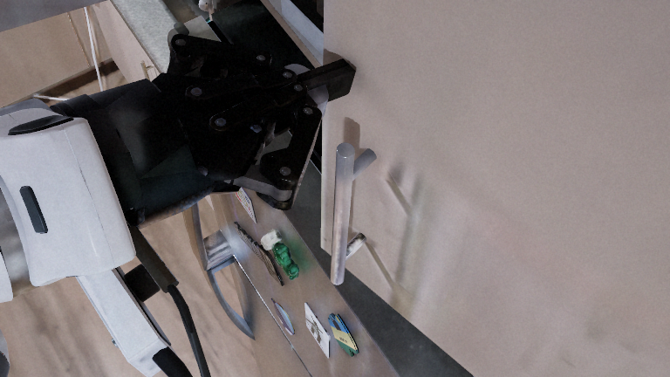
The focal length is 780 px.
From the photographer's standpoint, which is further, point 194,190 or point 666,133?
point 194,190

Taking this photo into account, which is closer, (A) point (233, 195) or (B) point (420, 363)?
(B) point (420, 363)

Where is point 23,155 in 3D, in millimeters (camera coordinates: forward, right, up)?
(319, -128, 13)

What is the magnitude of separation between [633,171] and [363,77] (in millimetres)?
179

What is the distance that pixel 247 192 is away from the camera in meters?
0.953

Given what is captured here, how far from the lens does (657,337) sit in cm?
44.0

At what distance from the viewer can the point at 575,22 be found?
32.7cm

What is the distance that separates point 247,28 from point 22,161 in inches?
26.56

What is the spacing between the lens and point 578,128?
0.370 metres

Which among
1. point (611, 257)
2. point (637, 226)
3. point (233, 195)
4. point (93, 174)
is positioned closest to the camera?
point (93, 174)

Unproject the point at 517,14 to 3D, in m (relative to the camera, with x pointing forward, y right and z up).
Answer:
(0.348, 0.082, 0.078)

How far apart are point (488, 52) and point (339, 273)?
1.017 feet

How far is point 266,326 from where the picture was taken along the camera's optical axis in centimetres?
143.7

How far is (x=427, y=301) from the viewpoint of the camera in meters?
0.645

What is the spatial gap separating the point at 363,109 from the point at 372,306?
1.061 ft

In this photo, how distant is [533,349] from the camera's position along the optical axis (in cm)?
56.4

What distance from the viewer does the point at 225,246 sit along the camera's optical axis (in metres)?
1.325
